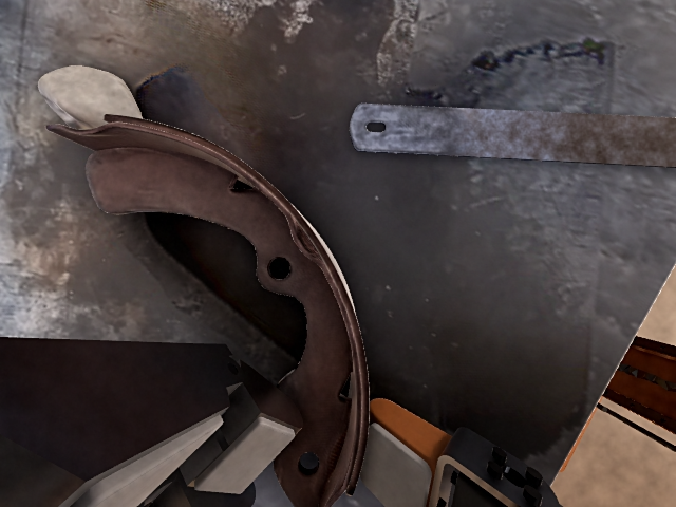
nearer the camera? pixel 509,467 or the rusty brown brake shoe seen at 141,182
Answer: pixel 509,467
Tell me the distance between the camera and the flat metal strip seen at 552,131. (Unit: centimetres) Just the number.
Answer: 12.3
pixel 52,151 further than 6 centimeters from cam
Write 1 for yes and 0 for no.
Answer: 1
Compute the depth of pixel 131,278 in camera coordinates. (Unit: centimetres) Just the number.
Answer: 12.8
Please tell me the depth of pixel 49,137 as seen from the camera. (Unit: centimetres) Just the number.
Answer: 13.1
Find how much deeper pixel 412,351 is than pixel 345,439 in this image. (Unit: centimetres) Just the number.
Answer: 2.4
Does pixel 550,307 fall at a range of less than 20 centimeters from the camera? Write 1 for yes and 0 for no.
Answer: 1
